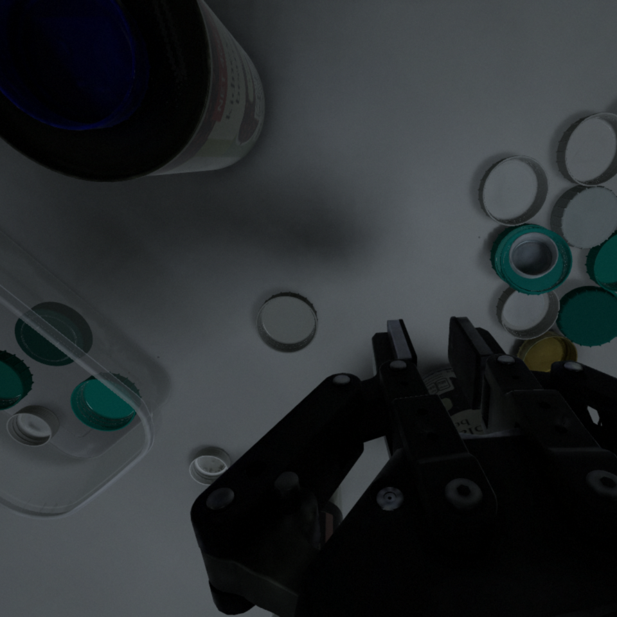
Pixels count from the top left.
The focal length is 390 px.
Which way is the green cap near <612, 265> from the fingertips, left or right, and how far, in centimeters? Count right as positive. 14.8
aligned with the surface at <453, 401> within 3 cm? Answer yes or no. No
gap between jaw tips and the white cap near <599, 157>, in centimeters? 17.6
What translation, sideways and vertical only, points the jaws at the surface at <328, 526>, in centimeters? Positive means right and up. [-4.8, -15.5]
is the surface at <545, 349> on the gripper's right side
Answer yes or no. Yes
Looking through the gripper camera, what's the vertical distance between the gripper's aim line and the green cap near <612, 265>, in centimeters? Positive means up. 0.4
Identify whether the end effector should move up or down in the wrist image to point at the surface at <545, 349>. down
